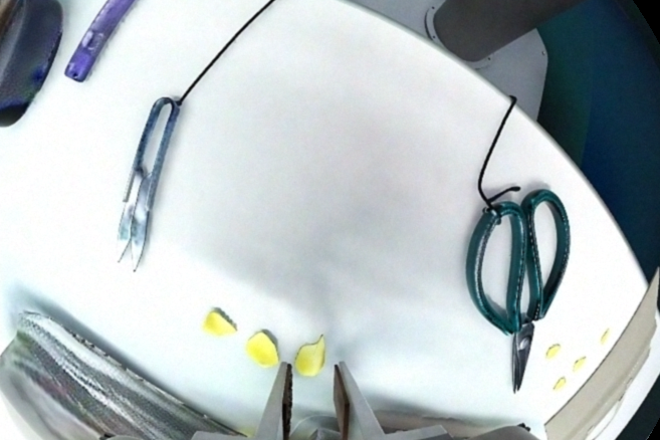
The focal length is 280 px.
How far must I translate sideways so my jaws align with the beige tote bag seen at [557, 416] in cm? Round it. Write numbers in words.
Thirty-one centimetres right.
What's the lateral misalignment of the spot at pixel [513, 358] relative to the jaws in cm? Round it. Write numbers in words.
Sixteen centimetres right.
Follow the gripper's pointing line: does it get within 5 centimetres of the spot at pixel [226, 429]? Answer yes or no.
No.
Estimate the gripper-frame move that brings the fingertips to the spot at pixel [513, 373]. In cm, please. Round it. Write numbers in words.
Seventeen centimetres right; three centimetres down; one centimetre forward.
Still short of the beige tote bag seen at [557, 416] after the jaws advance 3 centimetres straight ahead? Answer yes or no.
Yes.
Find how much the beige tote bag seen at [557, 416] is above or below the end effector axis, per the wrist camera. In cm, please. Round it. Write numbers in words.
Fourteen centimetres down.
